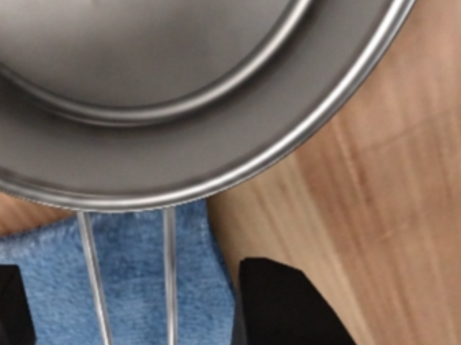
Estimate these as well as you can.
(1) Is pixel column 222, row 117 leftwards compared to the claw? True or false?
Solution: False
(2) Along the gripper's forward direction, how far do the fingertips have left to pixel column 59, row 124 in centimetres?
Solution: 3 cm
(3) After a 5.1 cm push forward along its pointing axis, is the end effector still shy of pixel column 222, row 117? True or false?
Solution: False
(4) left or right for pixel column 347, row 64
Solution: Right
